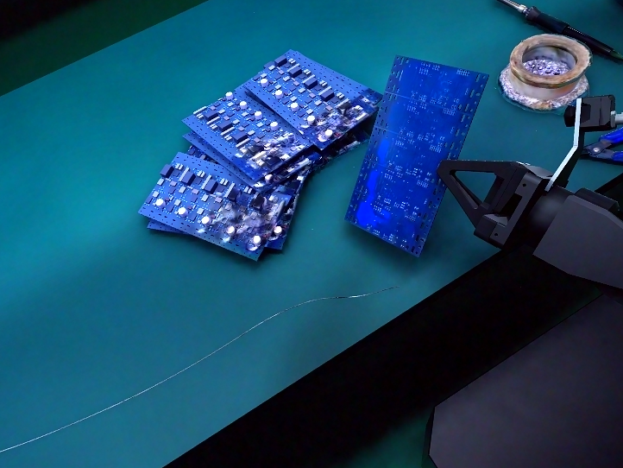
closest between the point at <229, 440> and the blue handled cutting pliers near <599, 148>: the blue handled cutting pliers near <599, 148>
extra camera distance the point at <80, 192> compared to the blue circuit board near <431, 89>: 8.0 inches
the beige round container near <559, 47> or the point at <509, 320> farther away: the point at <509, 320>
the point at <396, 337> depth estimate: 47.4 inches
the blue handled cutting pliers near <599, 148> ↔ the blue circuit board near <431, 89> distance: 10.2 inches
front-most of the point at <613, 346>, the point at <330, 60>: the point at <330, 60>
